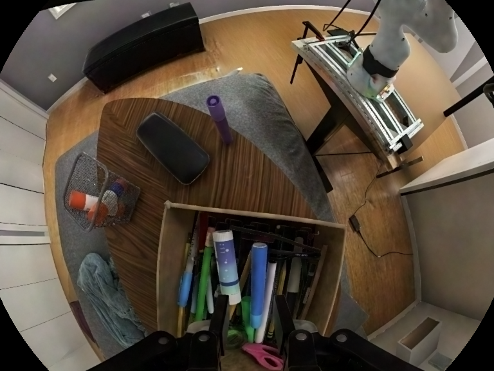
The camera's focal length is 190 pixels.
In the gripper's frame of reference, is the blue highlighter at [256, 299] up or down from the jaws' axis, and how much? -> The TCP, moving up or down in gripper coordinates to center on the blue highlighter at [256, 299], needs to go 2.3 inches down.
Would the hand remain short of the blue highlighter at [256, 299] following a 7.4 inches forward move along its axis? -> No.
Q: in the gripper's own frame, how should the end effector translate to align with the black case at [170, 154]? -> The end effector points straight at the black case at [170, 154] after shifting 4.8 inches left and 5.0 inches up.
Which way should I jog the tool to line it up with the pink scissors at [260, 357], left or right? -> To line up with the pink scissors at [260, 357], the gripper must shift right.
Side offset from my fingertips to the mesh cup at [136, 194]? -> Compared with the fingertips, the mesh cup at [136, 194] sits off to the side by 8.0 inches left.
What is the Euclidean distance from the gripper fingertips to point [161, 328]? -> Straight-line range from the fingertips to point [161, 328]: 6.5 inches.
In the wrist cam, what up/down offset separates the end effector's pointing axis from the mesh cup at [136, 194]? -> The up/down move of the end effector in its own frame that lines it up with the mesh cup at [136, 194] is 2.5 inches up.
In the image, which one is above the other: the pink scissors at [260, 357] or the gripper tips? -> In the image, the gripper tips are above the pink scissors at [260, 357].
